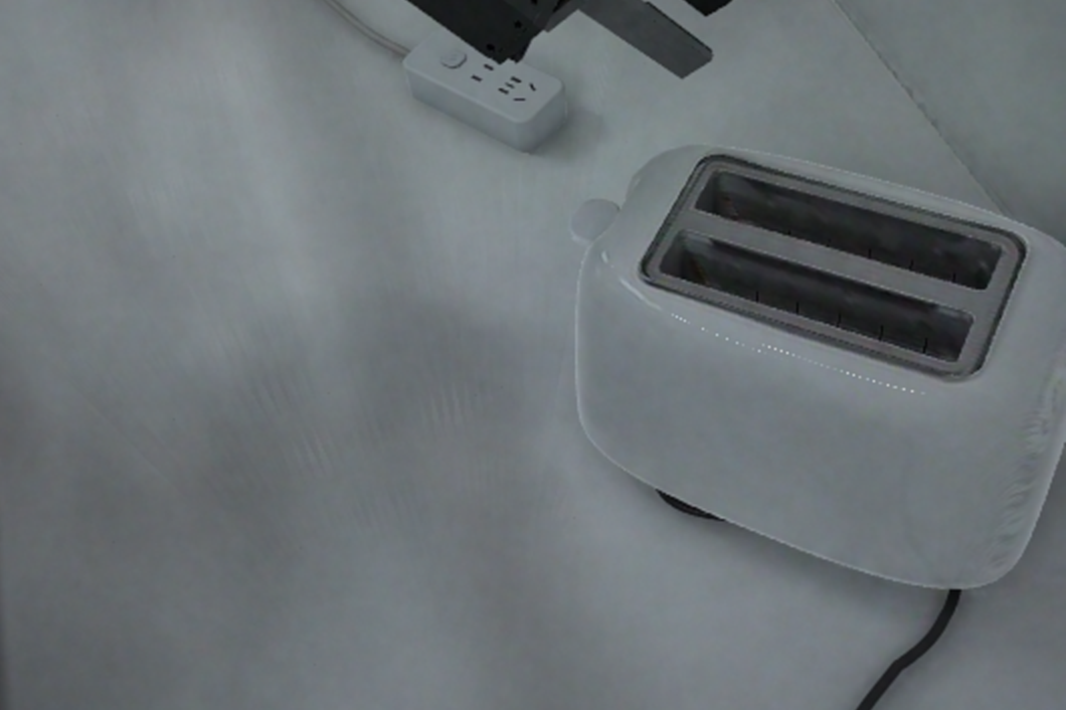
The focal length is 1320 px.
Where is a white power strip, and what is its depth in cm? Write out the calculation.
Position in the image: (449, 79)
Endpoints: (412, 51), (560, 126)
Apparent size = √((560 - 412)² + (126 - 51)²) = 166 px
Real size ≈ 12.1 cm
Distance from the camera = focal length · real size / apparent size = 1320 · 12.1 / 166 = 96.2 cm
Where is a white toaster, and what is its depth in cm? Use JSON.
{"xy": [733, 326], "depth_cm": 59.0}
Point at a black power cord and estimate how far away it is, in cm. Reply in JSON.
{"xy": [944, 614], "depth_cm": 65.0}
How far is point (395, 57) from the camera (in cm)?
98.1
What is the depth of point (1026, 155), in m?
0.77
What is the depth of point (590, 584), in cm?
70.4
